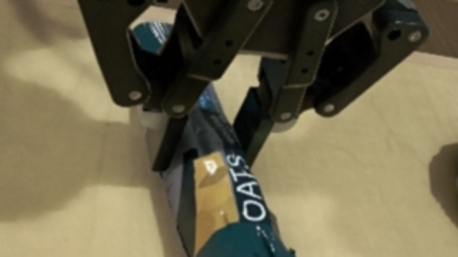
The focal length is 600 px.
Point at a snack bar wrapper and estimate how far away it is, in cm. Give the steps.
Position in the image: (204, 200)
Edges: (175, 218), (258, 183)
Size in pixels = √((258 - 175)² + (218 - 183)²) = 90 px
Actual size ≈ 3.8 cm
Depth = focal length · actual size / size in pixels = 600 · 3.8 / 90 = 25.3 cm
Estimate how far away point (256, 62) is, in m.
0.357
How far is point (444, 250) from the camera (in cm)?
31.1
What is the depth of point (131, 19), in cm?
19.1
